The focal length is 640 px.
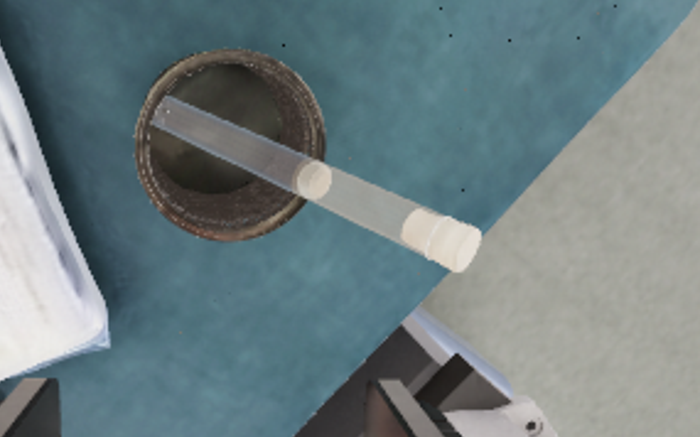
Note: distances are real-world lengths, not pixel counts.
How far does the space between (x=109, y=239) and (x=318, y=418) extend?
0.803ft

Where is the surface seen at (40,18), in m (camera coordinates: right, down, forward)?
(-0.170, -0.109, 0.332)

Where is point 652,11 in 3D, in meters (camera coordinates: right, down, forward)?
(0.186, -0.130, 0.450)

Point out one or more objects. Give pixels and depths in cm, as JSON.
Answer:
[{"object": "clear test tube", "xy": [210, 136], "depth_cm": 32.4}]

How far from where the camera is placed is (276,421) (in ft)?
1.468

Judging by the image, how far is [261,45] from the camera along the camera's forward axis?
375 millimetres

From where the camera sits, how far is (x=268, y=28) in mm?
374

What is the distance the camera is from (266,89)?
37.9cm

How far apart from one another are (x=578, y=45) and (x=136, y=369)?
35.4 centimetres

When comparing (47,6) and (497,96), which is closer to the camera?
(47,6)

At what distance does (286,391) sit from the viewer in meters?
0.443

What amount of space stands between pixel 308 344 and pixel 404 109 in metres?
0.169

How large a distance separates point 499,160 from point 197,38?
212 mm

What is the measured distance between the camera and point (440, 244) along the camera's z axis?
262 mm

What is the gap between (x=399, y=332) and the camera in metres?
0.526

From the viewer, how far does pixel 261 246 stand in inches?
16.08
